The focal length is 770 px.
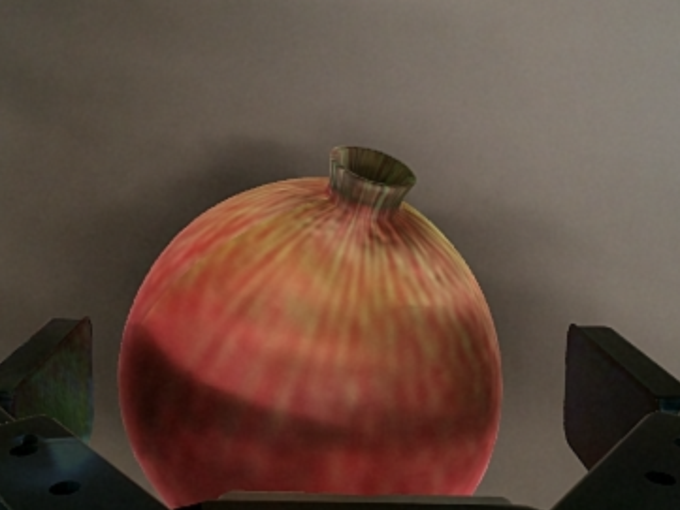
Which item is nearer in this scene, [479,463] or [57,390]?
[57,390]

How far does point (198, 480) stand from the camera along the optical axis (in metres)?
0.13

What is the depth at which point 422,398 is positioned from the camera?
13.0 cm

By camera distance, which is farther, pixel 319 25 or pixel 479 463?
pixel 319 25

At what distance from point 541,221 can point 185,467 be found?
0.354 feet

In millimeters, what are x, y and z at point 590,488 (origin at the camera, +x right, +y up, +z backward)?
(20, -19, -65)

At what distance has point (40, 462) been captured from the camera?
0.07 metres

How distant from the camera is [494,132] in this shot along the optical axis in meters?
0.19

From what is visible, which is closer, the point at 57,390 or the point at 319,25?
the point at 57,390

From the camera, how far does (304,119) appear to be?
187mm

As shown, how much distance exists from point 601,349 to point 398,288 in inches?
1.33

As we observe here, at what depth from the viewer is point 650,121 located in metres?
0.19

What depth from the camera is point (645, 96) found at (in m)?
0.19

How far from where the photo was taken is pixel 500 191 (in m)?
0.19

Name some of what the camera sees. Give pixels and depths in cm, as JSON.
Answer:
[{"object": "pomegranate", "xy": [390, 317], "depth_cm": 13.1}]

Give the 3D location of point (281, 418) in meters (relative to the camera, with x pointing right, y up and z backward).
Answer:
(-0.009, -0.026, -0.125)

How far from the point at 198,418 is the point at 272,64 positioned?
92mm

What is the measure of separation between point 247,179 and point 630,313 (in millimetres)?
103
